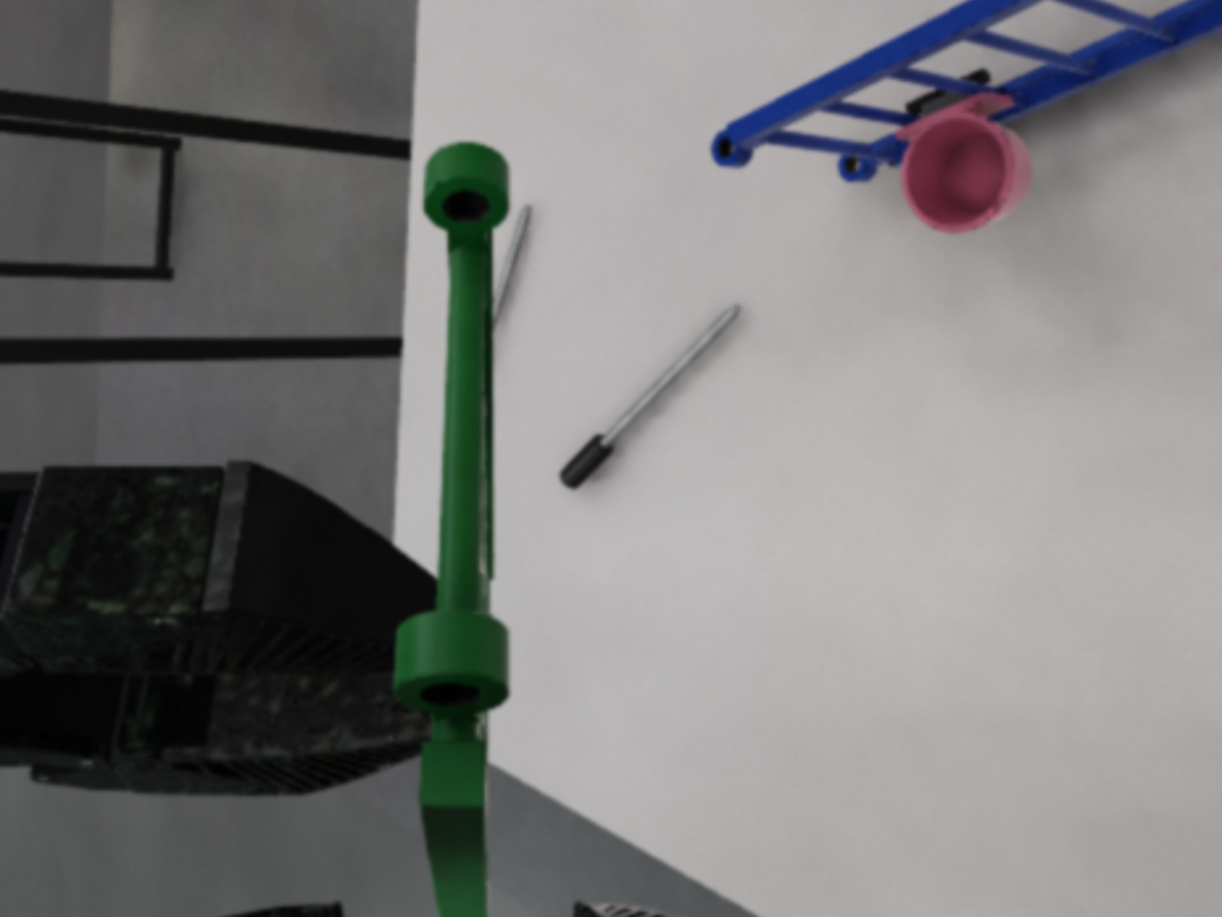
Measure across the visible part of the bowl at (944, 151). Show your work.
Physical size ≈ 4.4 cm
Opposite edges: (901, 166), (1029, 153)
Apparent size = √((1029 - 901)² + (166 - 153)²) = 129 px
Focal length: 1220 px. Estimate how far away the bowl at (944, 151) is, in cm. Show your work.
Depth = focal length · physical size / apparent size = 1220 · 4.4 / 129 = 41.6 cm
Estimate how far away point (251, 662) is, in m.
0.21
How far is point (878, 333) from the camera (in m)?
0.52
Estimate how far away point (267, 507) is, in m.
0.20
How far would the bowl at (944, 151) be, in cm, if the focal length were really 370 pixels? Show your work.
Depth = focal length · physical size / apparent size = 370 · 4.4 / 129 = 12.6 cm
